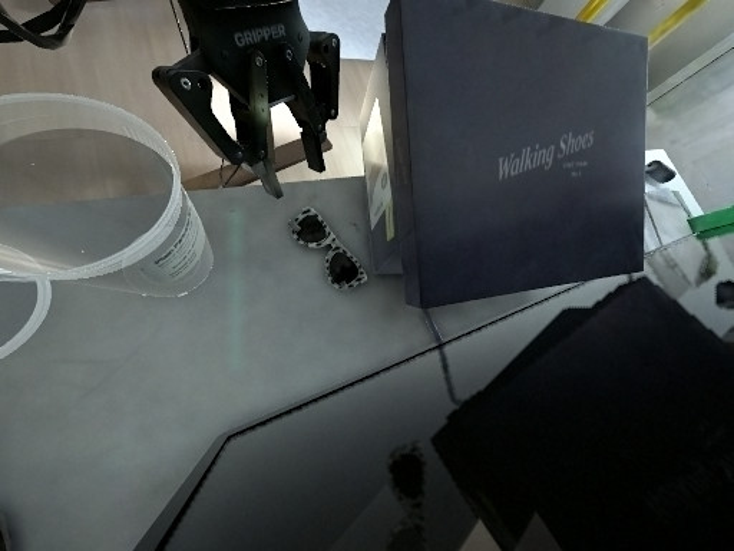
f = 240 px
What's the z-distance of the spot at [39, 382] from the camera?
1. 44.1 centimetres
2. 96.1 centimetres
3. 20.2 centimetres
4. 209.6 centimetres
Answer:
3. 20.2 centimetres
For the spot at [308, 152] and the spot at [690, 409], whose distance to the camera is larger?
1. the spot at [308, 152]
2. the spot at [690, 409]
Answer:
1. the spot at [308, 152]
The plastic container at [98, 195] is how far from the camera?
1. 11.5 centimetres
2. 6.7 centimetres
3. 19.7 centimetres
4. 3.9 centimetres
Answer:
3. 19.7 centimetres
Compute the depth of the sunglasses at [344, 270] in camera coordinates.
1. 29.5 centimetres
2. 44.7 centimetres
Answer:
1. 29.5 centimetres
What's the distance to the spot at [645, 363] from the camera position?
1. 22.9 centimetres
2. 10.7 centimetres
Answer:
2. 10.7 centimetres
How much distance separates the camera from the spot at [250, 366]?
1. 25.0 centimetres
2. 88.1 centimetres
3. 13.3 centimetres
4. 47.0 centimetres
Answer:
1. 25.0 centimetres
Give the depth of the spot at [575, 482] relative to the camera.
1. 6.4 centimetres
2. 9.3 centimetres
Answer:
1. 6.4 centimetres
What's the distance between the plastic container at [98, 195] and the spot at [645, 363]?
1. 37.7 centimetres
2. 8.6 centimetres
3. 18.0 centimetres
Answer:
1. 37.7 centimetres
